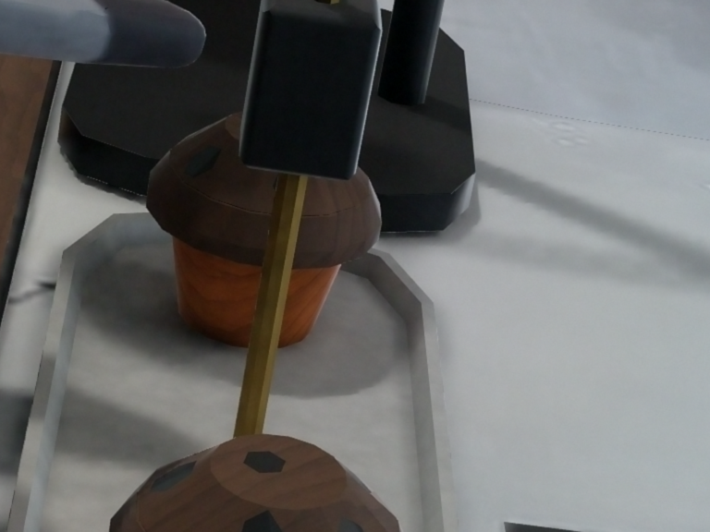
From the viewpoint of this photo, point <651, 527> is 44.9 cm away.
The depth of point <325, 507> is 34.9 cm.
Point <176, 229> appears at a camera distance of 46.2 cm.
The distance from point <166, 435> to point <576, 336> is 11.3 cm.
The distance of point <176, 229> from point <651, 527> is about 11.0 cm.
The z-distance from the camera to point <576, 336> is 51.5 cm.
